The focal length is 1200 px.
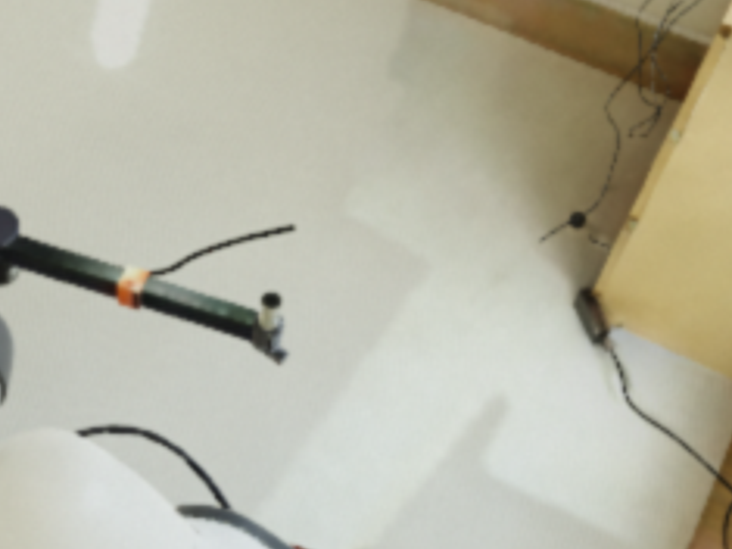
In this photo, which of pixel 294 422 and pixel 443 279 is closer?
pixel 294 422

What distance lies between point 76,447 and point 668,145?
63.86 inches

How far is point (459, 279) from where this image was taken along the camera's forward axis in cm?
245.0

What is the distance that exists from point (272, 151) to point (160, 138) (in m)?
0.244

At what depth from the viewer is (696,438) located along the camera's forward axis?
2.307 metres

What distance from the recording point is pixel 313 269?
7.926 feet

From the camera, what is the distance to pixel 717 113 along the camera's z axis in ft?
6.471

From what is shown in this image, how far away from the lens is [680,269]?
2246 mm

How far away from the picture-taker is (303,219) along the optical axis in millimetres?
2487

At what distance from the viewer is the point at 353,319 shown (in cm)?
235.8

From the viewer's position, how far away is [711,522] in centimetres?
221.4

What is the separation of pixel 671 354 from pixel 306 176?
2.648 ft

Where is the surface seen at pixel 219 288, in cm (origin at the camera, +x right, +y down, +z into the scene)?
(-29.1, 2.8, 235.9)

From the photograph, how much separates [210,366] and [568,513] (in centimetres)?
69.2

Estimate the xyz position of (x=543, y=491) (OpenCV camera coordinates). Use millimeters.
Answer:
(309, 384, 2198)

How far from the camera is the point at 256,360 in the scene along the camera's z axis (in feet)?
7.461

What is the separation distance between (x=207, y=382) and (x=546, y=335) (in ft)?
2.192

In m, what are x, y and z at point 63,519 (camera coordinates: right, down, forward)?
(-0.146, 0.118, 0.569)

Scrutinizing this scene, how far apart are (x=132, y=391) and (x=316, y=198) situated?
1.957 ft

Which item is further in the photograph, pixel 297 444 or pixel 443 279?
pixel 443 279
